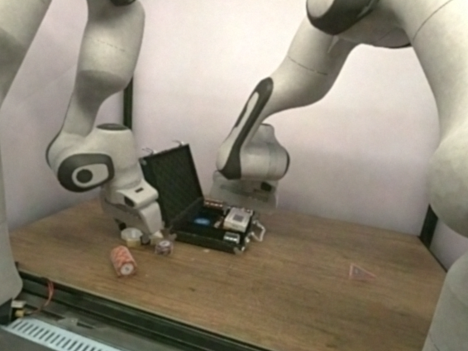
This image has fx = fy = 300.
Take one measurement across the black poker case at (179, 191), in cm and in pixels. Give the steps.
Actual size: about 36.3 cm
Endpoints: (143, 156), (242, 254)
Apparent size = sqrt((242 - 143)^2 + (254 - 156)^2) = 139 px
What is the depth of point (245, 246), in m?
0.794
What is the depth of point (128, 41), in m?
0.572
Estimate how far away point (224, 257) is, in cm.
76.5
